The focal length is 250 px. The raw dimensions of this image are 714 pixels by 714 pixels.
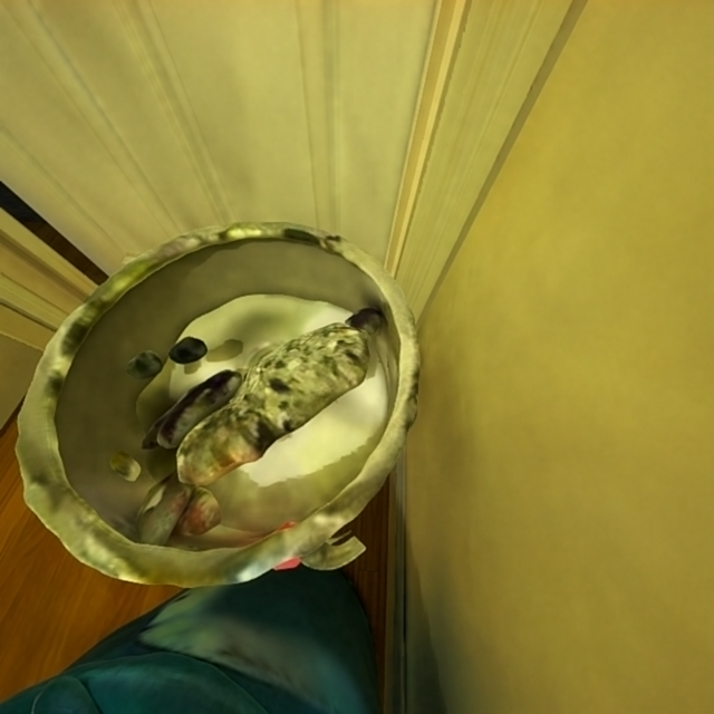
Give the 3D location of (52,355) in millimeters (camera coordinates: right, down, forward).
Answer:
(-336, -2, 277)

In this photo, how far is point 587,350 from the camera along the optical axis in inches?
6.07

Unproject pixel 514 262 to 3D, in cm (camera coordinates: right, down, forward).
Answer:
(14.9, -8.9, 23.7)

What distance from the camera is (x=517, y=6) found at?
0.590 feet

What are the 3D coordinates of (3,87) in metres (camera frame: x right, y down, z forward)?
(-0.506, -0.386, 0.360)

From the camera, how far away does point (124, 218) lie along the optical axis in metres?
0.534

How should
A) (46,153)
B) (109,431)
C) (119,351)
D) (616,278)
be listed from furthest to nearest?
(46,153)
(119,351)
(109,431)
(616,278)

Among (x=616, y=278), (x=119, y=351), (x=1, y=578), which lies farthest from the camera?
(x=1, y=578)

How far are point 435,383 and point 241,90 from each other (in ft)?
1.572

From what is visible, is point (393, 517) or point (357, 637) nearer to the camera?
point (357, 637)

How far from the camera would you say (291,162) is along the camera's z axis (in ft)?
1.229

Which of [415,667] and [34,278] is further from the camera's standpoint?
[34,278]

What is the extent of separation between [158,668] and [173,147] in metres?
0.599

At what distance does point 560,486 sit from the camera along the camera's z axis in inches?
6.42

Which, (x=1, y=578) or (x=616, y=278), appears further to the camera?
(x=1, y=578)

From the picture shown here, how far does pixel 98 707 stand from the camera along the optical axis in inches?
6.40

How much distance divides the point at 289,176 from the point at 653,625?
544 mm

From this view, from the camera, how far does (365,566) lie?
1.962 feet

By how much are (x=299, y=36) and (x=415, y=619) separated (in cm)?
78.8

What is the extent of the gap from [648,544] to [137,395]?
564 millimetres

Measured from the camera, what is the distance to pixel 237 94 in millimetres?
317

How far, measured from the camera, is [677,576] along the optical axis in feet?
0.340

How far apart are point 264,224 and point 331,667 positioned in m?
0.554
